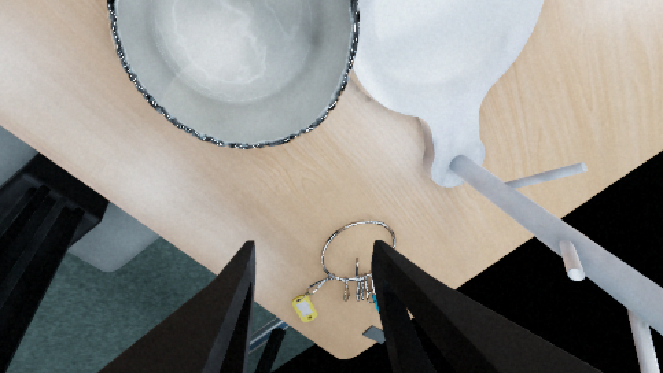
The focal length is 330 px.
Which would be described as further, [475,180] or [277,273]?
[277,273]

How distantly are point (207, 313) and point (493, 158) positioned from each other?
373 millimetres

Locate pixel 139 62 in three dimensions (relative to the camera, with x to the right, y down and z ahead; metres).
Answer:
(-0.113, -0.073, 0.170)

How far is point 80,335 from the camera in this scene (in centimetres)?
108.5

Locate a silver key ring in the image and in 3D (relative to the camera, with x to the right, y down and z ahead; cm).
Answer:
(305, 311), at (-3.9, 14.6, 41.5)

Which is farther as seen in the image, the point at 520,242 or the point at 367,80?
the point at 520,242

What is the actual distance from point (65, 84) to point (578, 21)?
43.4 centimetres

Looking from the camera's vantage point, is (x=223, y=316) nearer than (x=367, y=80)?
Yes

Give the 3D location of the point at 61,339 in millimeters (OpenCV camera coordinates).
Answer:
(-936, 517, 1067)

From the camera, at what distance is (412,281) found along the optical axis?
0.10 metres

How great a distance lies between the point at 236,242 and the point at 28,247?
0.36 m

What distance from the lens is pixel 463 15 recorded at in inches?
10.31

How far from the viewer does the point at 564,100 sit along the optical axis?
0.37 metres

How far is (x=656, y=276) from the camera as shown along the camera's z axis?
1.13 meters

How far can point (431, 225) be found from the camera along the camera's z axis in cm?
41.1

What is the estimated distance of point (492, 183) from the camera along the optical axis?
0.30 meters

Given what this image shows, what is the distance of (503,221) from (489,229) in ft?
0.06

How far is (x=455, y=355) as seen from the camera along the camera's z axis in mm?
78
